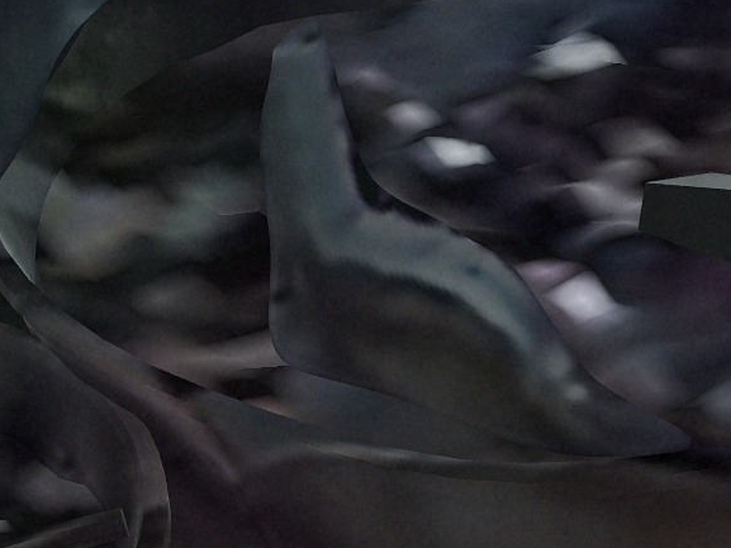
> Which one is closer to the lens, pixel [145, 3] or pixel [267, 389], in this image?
pixel [267, 389]
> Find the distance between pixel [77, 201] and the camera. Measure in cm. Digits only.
82.0
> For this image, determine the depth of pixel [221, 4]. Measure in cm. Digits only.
91.2
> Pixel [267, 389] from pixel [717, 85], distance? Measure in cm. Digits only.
25.7
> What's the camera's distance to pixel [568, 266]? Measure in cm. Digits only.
77.5
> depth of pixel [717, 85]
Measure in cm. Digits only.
88.8
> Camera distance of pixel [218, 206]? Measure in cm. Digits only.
81.6
